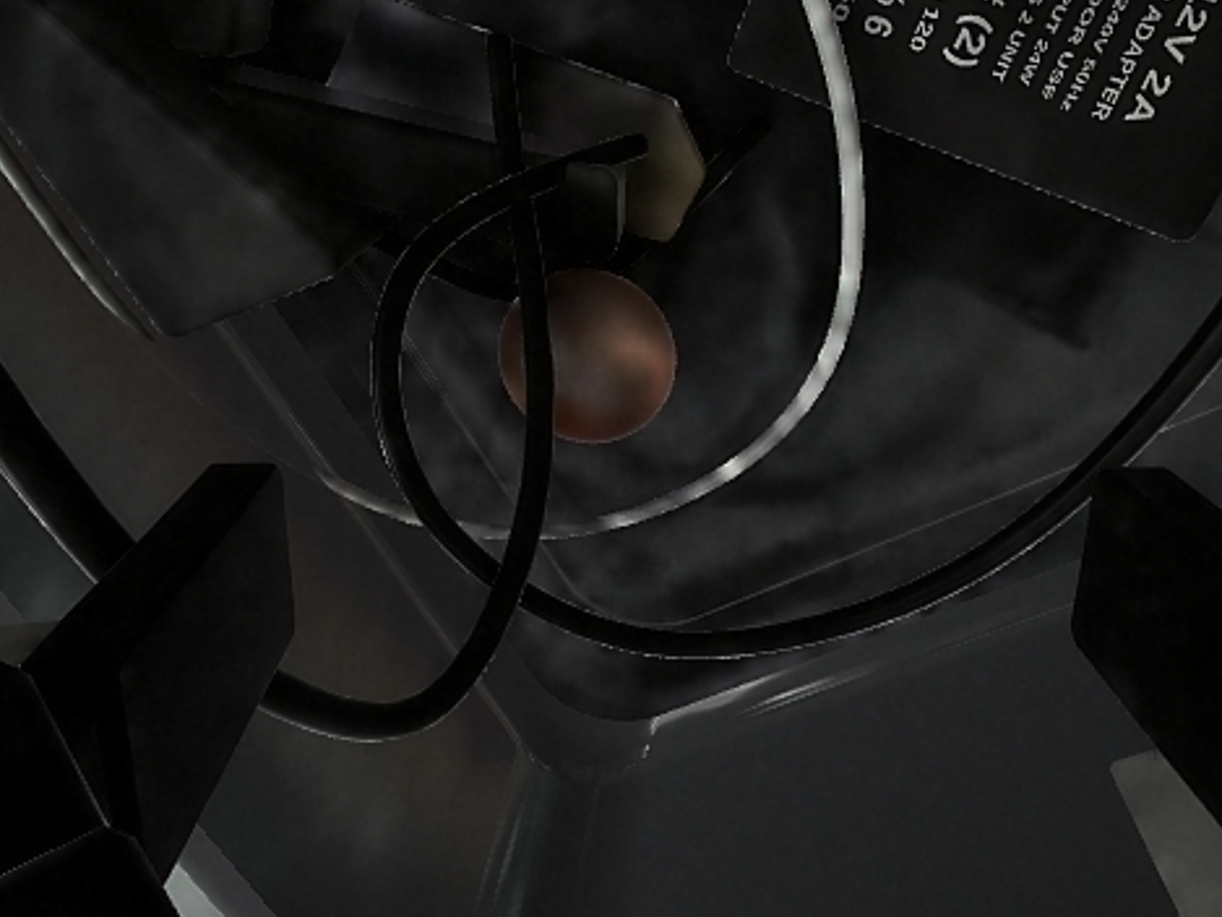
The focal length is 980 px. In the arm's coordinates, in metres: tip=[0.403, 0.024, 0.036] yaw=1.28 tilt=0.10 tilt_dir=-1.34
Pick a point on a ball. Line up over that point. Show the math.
Ball: at (590, 360)
Where the gripper would land: (673, 271)
Offset right in the image ≈ -0.015 m
Offset up in the image ≈ -0.003 m
Image right, in the arm's axes = (cos(yaw), sin(yaw)) = (cos(1.28), sin(1.28)) = (0.287, 0.958)
Image up, in the arm's axes = (-sin(yaw), cos(yaw)) = (-0.958, 0.287)
Move = offset right × image right + offset up × image up = -0.015 × (0.287, 0.958) + (-0.003) × (-0.958, 0.287) = (-0.001, -0.015) m
New position = tip + move = (0.403, 0.024) + (-0.001, -0.015) = (0.402, 0.009) m
Length of the move = √((-0.001)² + (-0.015)²) = 0.015 m
Lined up before moving (within 0.02 m)? 0.015 < 0.02, so yes
